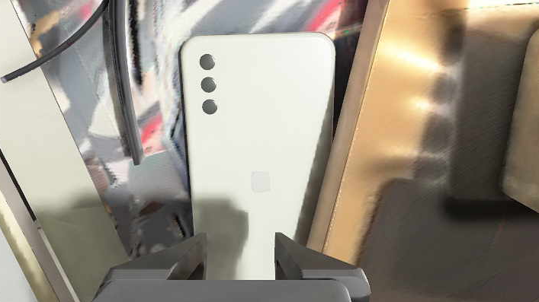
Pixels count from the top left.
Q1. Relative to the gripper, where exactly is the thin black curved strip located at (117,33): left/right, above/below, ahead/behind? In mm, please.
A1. 55 mm to the left, 91 mm up and 29 mm forward.

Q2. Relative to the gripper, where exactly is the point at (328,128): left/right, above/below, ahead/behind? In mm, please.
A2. 45 mm to the right, 43 mm up and 44 mm forward.

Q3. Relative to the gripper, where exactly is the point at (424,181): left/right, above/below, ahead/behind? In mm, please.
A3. 86 mm to the right, 26 mm up and 14 mm forward.

